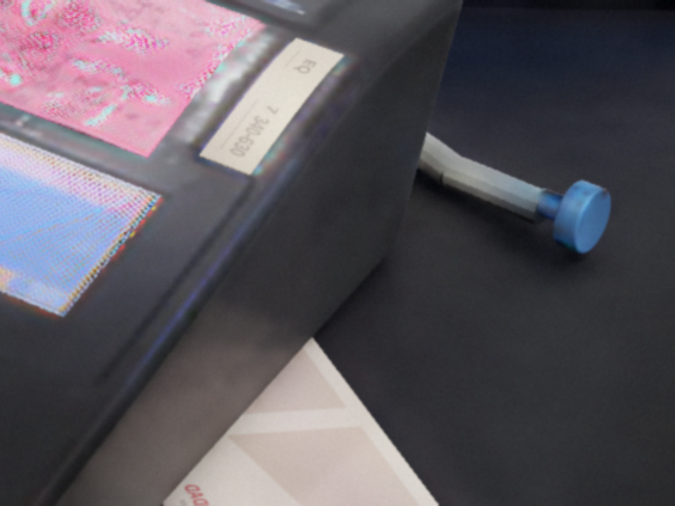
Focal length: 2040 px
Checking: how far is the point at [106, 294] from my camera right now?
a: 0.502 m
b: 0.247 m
a: 0.502 m
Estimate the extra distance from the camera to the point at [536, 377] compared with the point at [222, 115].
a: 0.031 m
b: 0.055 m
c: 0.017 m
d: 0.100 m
d: 0.100 m
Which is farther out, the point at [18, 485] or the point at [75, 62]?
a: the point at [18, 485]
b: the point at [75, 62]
b: the point at [75, 62]
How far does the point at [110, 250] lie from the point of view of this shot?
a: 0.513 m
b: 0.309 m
a: 0.513 m
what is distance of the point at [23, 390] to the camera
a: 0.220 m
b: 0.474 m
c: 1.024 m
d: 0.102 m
b: 0.474 m
